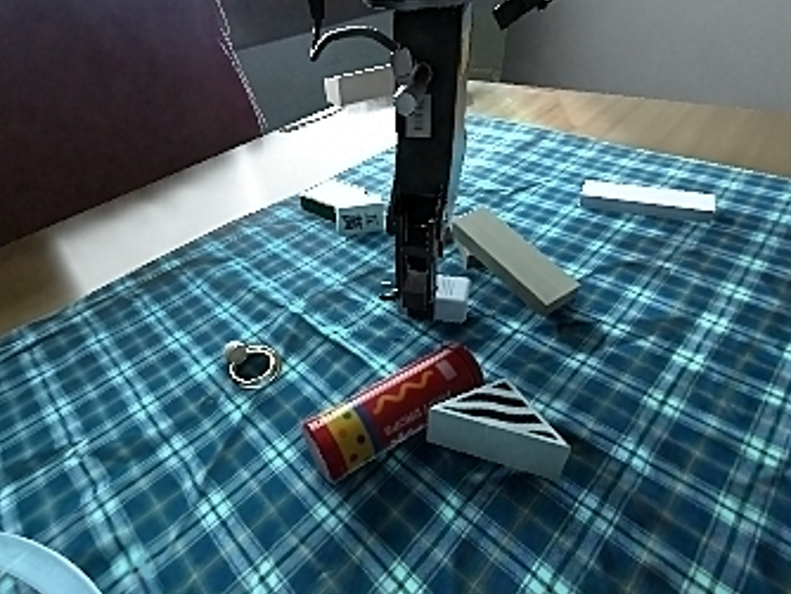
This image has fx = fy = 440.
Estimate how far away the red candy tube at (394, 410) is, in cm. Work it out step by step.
Real size ≈ 9.0 cm
Opposite edges: (313, 456), (479, 364)
Size in pixels = √((479 − 313)² + (456 − 364)²) = 190 px
Distance = focal length × real size ÷ size in pixels = 440 × 9.0 ÷ 190 = 20.8 cm
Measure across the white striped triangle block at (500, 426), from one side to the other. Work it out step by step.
Real size ≈ 3.6 cm
Opposite edges: (490, 461), (513, 386)
Size in pixels = √((513 − 490)² + (461 − 386)²) = 78 px
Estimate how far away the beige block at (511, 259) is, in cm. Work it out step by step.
Real size ≈ 8.9 cm
Opposite edges: (461, 217), (563, 303)
Size in pixels = √((563 − 461)² + (303 − 217)²) = 133 px
Distance = focal length × real size ÷ size in pixels = 440 × 8.9 ÷ 133 = 29.4 cm
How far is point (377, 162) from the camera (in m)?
0.480
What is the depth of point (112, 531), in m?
0.196
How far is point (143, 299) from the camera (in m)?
0.327
